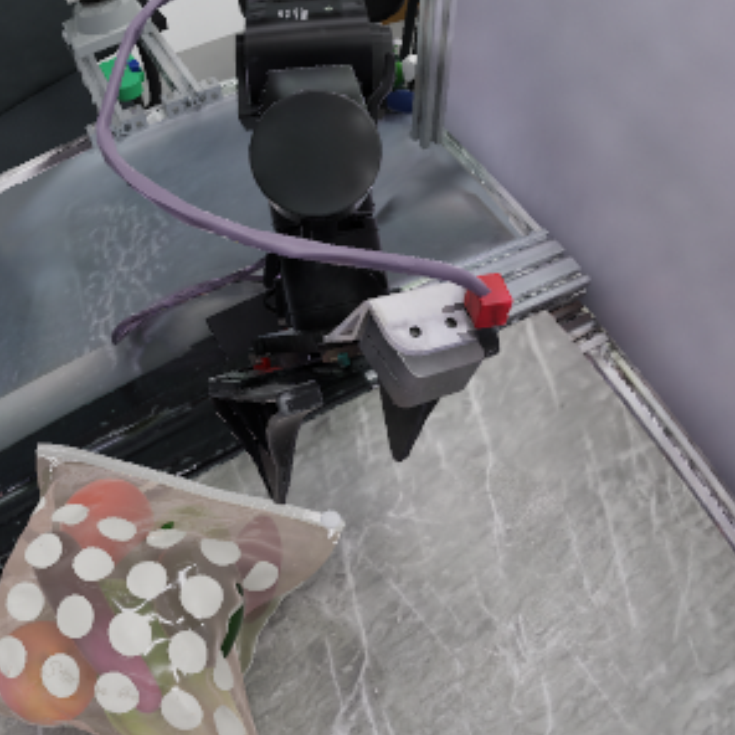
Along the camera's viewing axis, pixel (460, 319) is three hundred thirteen millimetres out.
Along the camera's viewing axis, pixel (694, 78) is four hundred eighty-nine millimetres out.
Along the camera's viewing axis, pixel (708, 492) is six hundred thirty-two millimetres out.
